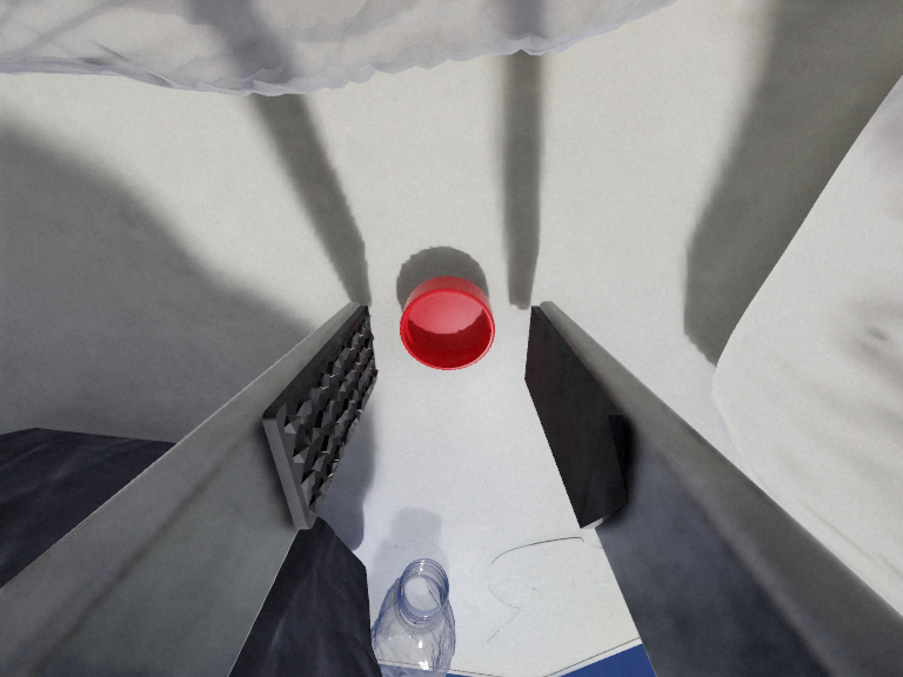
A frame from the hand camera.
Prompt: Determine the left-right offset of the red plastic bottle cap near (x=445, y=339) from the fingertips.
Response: Compared with the fingertips, the red plastic bottle cap near (x=445, y=339) sits off to the side by 0.2 centimetres to the left.

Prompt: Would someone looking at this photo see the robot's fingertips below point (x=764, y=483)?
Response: No.

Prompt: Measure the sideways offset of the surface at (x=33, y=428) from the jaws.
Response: The TCP must translate sideways to align with the surface at (x=33, y=428), by 18.6 centimetres to the left.

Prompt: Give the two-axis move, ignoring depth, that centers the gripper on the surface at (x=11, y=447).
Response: In the plane at right angles to the fingers, the tool must move to align with the surface at (x=11, y=447) by 17.2 centimetres to the left and 4.9 centimetres down.

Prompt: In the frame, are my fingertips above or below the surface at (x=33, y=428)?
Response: In the frame, the fingertips are above the surface at (x=33, y=428).

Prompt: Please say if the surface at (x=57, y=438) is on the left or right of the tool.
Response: From the hand's current position, the surface at (x=57, y=438) is to the left.

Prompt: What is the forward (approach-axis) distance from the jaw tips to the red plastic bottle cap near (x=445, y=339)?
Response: Measured along the approach axis, the fingertips are short of the red plastic bottle cap near (x=445, y=339) by 1.7 centimetres.

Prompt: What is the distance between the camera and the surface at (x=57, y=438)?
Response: The distance from the camera to the surface at (x=57, y=438) is 13.0 centimetres.

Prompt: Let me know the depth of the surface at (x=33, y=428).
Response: The surface at (x=33, y=428) appears at a camera distance of 13.8 centimetres.

